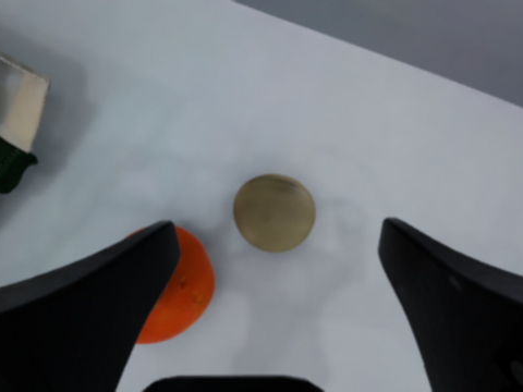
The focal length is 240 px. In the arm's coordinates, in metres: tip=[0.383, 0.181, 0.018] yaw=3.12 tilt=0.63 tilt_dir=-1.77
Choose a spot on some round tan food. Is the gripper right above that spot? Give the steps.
Round tan food: pixel (292, 212)
Going straight down, the gripper lands at: (271, 239)
Offset right in the picture ≈ 0.017 m
Offset up in the picture ≈ 0.020 m
Picture right, in the arm's axes = (cos(yaw), sin(yaw)) = (cos(3.12), sin(3.12)) = (-1.000, 0.022)
Picture up, in the arm's axes = (-sin(yaw), cos(yaw)) = (-0.022, -1.000)
Move = offset right · picture right + offset up · picture up = 0.017 · (-1.000, 0.022) + 0.020 · (-0.022, -1.000) = (-0.017, -0.020) m
Target = tip + move = (0.383, 0.181) + (-0.017, -0.020) = (0.366, 0.161) m
Distance to move = √((-0.017)² + (-0.020)²) = 0.026 m
Lined up (within 0.02 m)? 0.026 ≥ 0.02, so no
